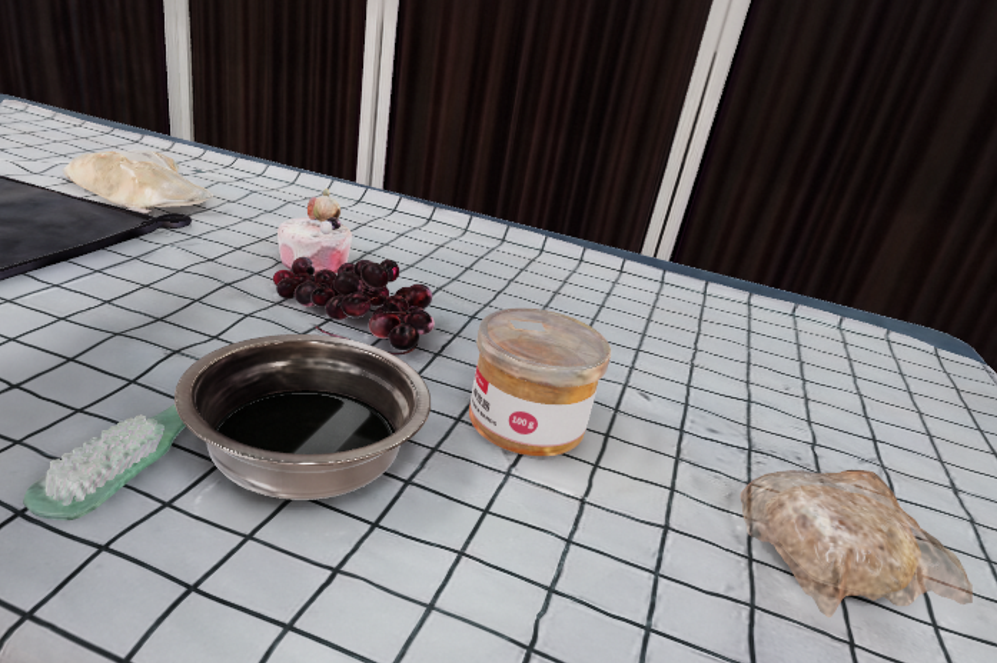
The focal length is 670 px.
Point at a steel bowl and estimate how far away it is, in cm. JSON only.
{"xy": [311, 415], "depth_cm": 40.8}
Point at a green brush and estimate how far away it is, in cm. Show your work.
Position in the image: (126, 442)
Edge pixels: (90, 440), (119, 490)
Size in the image = sqrt((119 - 90)^2 + (490 - 440)^2) = 58 px
True size: about 3.0 cm
Depth = focal length * true size / size in the image = 670 * 3.0 / 58 = 34.7 cm
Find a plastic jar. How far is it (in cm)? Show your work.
Position in the image: (541, 412)
Edge pixels: (470, 396), (587, 423)
Size in the image = sqrt((587 - 470)^2 + (423 - 396)^2) = 120 px
True size: about 7.7 cm
Depth = focal length * true size / size in the image = 670 * 7.7 / 120 = 43.0 cm
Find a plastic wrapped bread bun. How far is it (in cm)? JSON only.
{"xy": [826, 510], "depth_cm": 36.8}
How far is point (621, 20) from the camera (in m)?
0.975
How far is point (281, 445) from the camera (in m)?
0.378
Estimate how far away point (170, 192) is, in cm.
69.1
